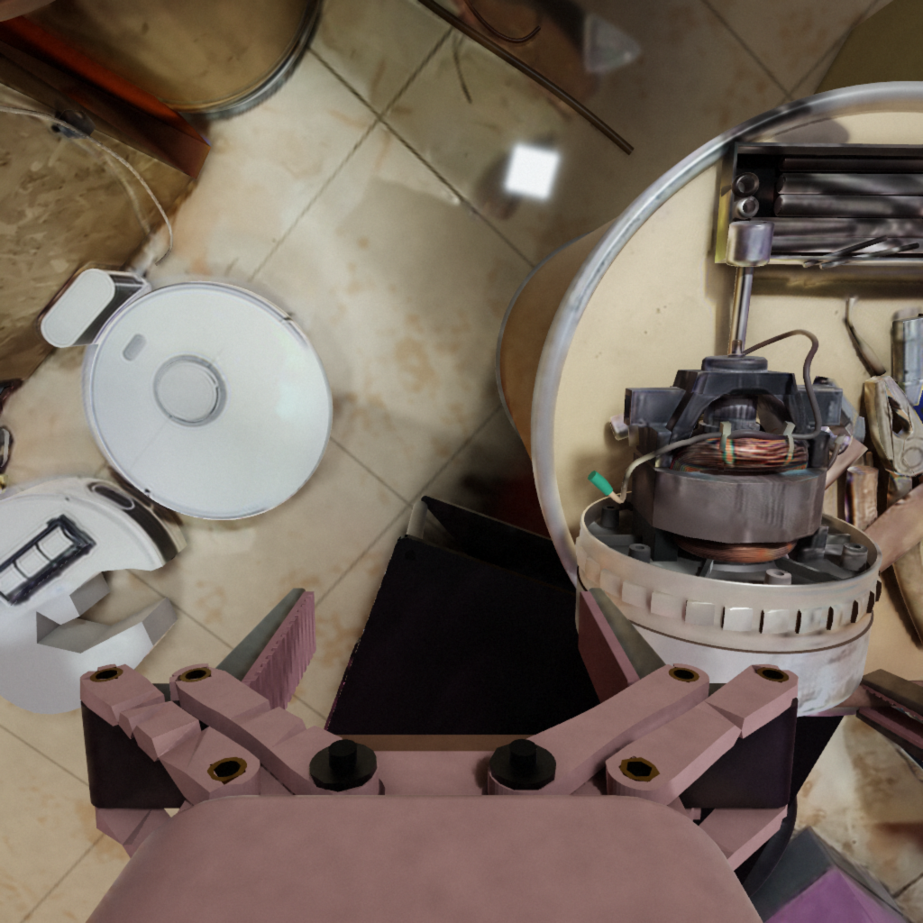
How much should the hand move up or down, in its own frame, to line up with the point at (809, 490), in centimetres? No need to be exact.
up by 2 centimeters

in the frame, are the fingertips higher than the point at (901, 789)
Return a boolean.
true

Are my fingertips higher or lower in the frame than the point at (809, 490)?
lower

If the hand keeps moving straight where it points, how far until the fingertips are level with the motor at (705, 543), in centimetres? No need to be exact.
9 centimeters

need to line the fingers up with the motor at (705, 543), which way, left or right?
right

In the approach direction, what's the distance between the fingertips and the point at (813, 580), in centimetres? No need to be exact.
8 centimeters

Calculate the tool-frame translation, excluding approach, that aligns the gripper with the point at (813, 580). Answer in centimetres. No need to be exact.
right by 17 centimeters, then down by 2 centimeters

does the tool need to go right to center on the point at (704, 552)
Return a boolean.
true

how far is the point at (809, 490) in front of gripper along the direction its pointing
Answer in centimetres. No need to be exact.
8 centimeters

